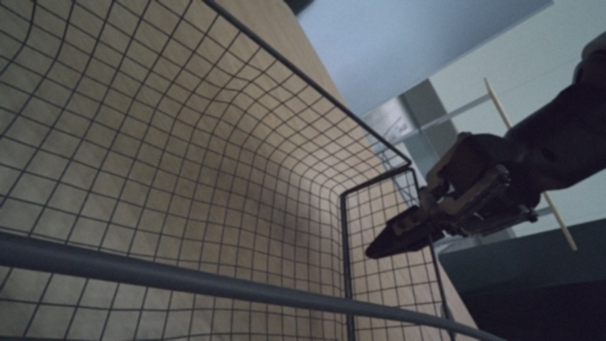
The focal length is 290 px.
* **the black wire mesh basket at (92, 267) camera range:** 3.9 cm
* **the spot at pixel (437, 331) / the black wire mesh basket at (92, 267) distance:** 46.3 cm
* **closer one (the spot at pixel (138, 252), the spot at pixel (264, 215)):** the spot at pixel (138, 252)
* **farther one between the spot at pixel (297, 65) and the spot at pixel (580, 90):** the spot at pixel (297, 65)
